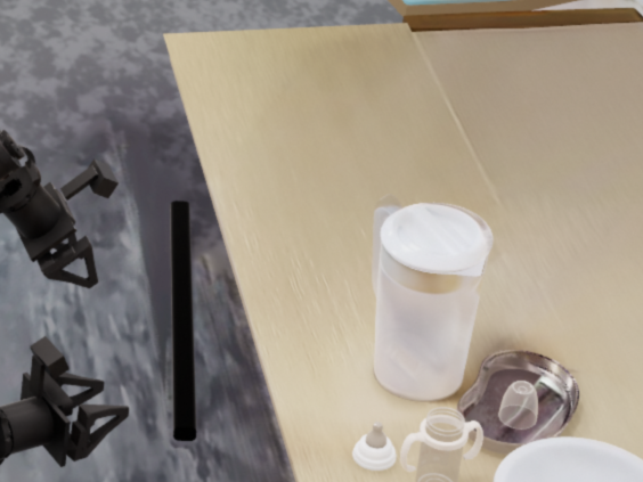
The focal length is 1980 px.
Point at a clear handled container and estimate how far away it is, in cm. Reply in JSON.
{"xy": [433, 472], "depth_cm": 229.0}
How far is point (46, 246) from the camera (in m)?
2.37
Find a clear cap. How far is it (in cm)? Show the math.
Pixel: (523, 409)
Endpoints: (514, 428), (527, 381)
Apparent size = √((527 − 514)² + (428 − 381)²) = 49 px
True size ≈ 5.9 cm
Distance = focal length × true size ÷ apparent size = 1980 × 5.9 ÷ 49 = 238.4 cm
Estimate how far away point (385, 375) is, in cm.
246.5
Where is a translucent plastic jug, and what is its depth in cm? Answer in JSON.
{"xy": [425, 357], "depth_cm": 241.6}
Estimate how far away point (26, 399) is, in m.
2.31
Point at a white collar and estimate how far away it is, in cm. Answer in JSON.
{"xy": [387, 452], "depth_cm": 235.0}
